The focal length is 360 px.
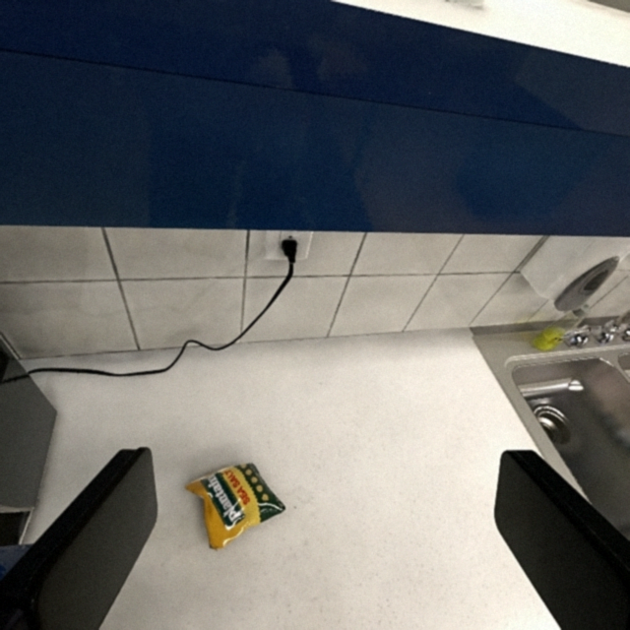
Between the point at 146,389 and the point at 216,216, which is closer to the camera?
the point at 216,216

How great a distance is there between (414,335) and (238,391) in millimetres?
461

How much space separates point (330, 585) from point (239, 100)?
2.123 feet

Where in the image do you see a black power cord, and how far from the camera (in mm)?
(30,372), 567 mm

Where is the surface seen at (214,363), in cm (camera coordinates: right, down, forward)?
(-20.9, 10.1, 74.4)

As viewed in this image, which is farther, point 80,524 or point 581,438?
point 581,438

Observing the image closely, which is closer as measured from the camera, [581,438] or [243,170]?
[243,170]

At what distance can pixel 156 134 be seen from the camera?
0.350 feet

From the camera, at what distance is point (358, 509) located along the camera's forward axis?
621 mm

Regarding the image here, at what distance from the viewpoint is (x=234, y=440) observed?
653 millimetres

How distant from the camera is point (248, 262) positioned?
0.611 metres

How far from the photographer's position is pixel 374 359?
835 mm

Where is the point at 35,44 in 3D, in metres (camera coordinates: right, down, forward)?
(-0.066, -0.064, 0.085)

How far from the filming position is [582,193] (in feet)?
0.555

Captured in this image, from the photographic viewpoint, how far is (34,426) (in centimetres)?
53.6

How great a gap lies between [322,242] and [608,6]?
448mm

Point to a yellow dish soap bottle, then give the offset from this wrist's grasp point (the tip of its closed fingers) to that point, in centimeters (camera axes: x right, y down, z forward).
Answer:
[552,332], offset (59.9, 0.4, 80.6)

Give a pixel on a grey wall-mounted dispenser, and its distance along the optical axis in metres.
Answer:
(577, 298), 0.742 metres

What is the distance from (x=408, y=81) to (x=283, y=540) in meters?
0.633

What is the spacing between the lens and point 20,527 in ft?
1.659
